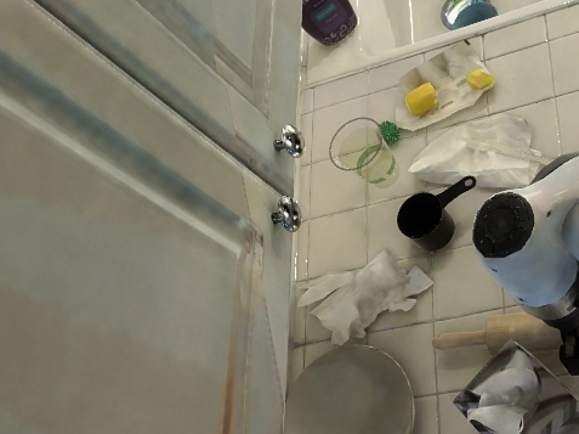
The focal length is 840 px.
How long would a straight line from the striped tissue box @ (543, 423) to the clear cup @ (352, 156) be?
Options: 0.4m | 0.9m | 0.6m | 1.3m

0.6m

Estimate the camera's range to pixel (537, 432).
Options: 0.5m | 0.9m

0.9m

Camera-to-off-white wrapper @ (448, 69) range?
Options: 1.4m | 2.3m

1.4m

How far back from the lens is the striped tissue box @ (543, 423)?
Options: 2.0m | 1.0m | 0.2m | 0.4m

1.0m

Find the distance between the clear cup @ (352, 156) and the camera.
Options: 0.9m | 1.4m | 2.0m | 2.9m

1.4m

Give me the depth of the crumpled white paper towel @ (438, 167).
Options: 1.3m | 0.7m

1.3m

